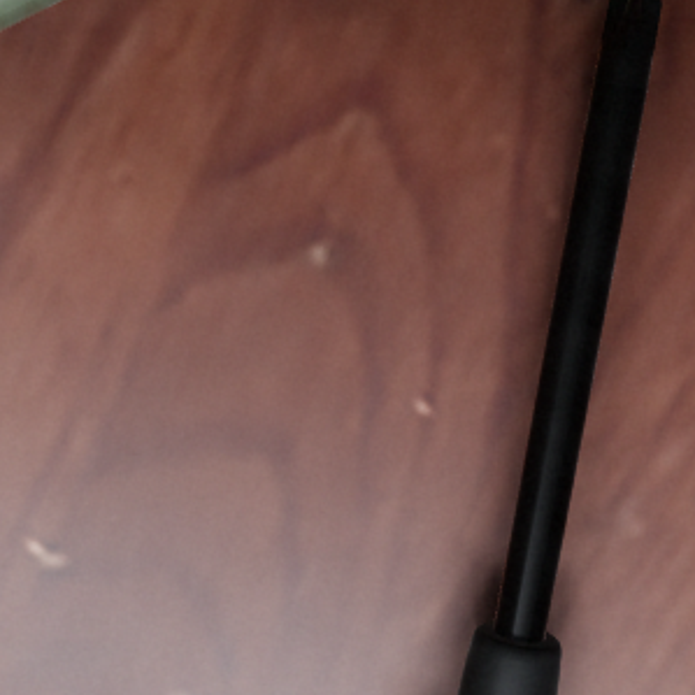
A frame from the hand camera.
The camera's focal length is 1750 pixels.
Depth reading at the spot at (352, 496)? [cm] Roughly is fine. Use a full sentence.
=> The spot at (352, 496) is at a depth of 18 centimetres.
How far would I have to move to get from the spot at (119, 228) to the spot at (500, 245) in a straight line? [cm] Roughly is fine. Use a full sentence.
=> distance from the spot at (119, 228) to the spot at (500, 245) is roughly 4 centimetres
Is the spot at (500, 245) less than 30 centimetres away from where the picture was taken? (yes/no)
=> Yes
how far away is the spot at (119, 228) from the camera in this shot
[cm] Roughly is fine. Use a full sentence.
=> Measured from the camera, the spot at (119, 228) is 17 centimetres away.
